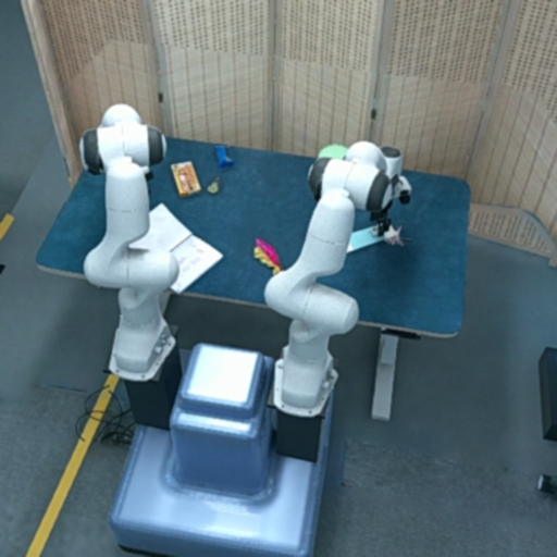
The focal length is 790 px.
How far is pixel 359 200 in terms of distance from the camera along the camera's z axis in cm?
199.7

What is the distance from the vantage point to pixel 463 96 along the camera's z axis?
3041 millimetres

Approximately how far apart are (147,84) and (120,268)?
44.00 inches

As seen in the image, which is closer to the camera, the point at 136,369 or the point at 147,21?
the point at 136,369

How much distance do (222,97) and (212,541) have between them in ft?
5.47

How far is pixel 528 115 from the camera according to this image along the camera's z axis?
10.121 ft

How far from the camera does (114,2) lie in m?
2.75

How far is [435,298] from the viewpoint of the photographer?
2.54 meters

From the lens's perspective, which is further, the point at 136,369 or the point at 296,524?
the point at 296,524

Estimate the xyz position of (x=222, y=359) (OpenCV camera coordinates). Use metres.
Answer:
(-0.166, 0.240, 2.344)

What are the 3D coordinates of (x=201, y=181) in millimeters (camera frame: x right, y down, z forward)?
(-277, -352, 2857)

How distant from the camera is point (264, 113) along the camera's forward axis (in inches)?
129.86

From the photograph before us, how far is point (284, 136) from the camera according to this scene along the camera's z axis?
11.027ft

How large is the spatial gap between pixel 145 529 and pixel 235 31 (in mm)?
1784

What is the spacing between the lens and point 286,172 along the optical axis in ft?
9.49

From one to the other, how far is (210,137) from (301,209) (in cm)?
67.0

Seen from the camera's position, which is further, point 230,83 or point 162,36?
point 230,83
